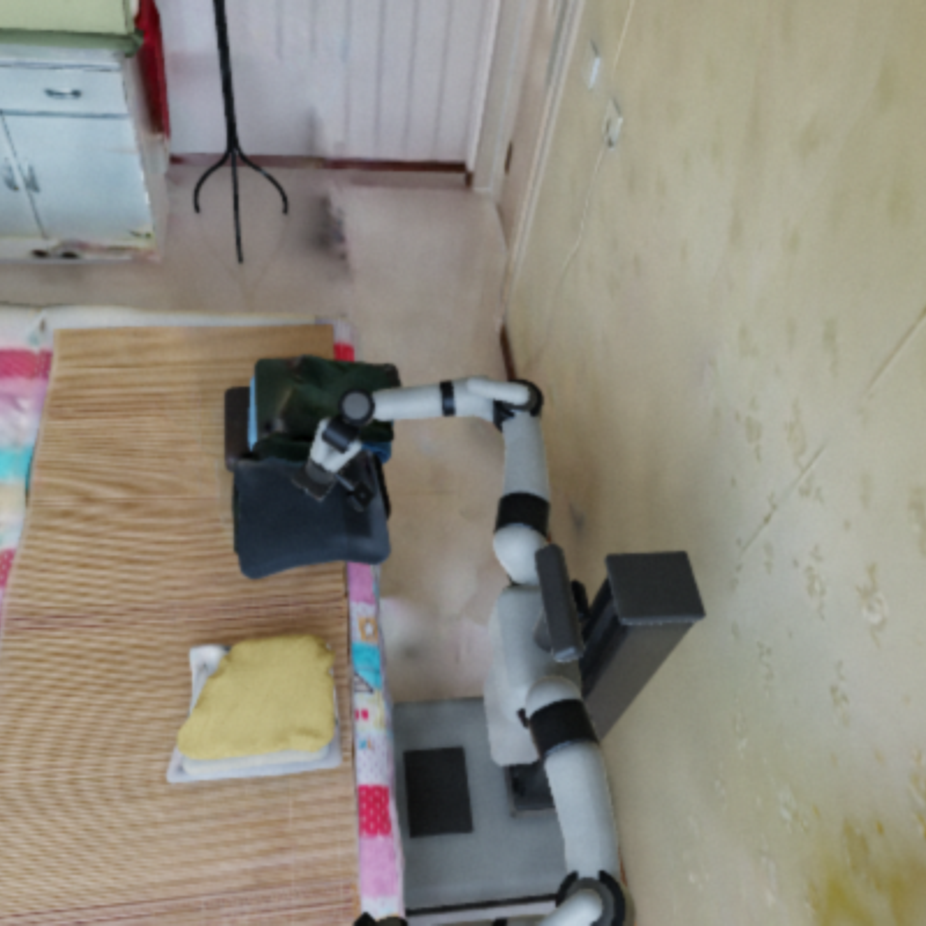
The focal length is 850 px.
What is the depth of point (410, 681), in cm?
237.7
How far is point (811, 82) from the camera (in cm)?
122.3
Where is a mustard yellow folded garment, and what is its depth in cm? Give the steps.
Pixel: (283, 670)
Opposite edges: (199, 696), (333, 696)
Apparent size = 333 − 199 = 134 px
Real size ≈ 25.8 cm
Distance = focal length × real size / apparent size = 850 × 25.8 / 134 = 163.7 cm
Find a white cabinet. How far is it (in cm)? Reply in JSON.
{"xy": [65, 96], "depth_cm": 260.6}
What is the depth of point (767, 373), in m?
1.366
